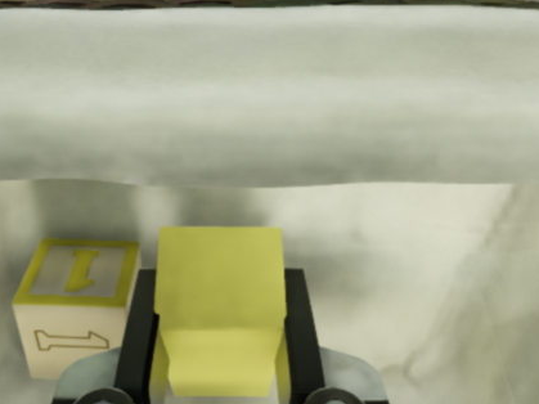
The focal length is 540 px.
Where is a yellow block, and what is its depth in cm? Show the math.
Location: (232, 287)
Opposite edges: (154, 311), (286, 311)
Size in pixels = 286 - 154 = 132 px
True size ≈ 2.9 cm
Distance = focal length × true size / size in pixels = 540 × 2.9 / 132 = 11.9 cm
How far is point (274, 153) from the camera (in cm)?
5.8
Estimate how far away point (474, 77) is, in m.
0.064
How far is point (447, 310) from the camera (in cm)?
17.8
